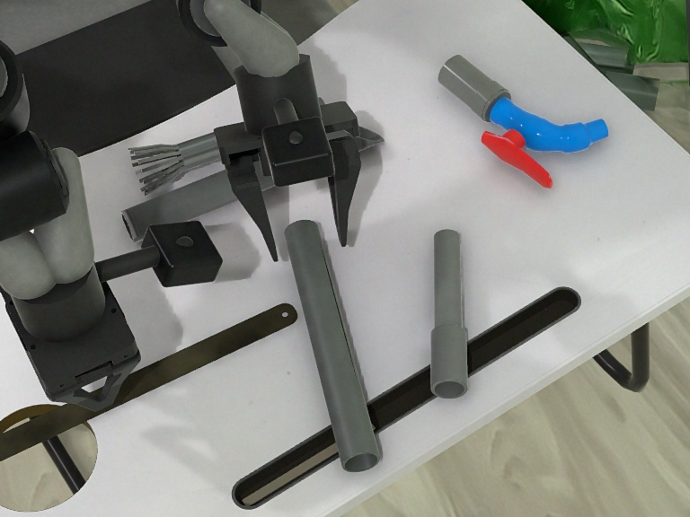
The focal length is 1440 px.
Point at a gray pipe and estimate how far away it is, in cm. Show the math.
Position in the image: (331, 370)
Edges: (312, 350), (349, 341)
Span in pixels = sqrt((349 - 312)**2 + (350 - 341)**2) = 38 px
Real span ~ 2.8 cm
Depth = focal length * real span / span in pixels = 1440 * 2.8 / 38 = 106.1 cm
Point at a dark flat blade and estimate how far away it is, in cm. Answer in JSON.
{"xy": [260, 328], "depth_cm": 108.9}
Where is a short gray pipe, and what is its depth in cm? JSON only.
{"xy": [443, 362], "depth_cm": 103.4}
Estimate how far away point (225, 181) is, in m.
1.143
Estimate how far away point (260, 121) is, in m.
1.030
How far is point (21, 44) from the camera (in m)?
1.376
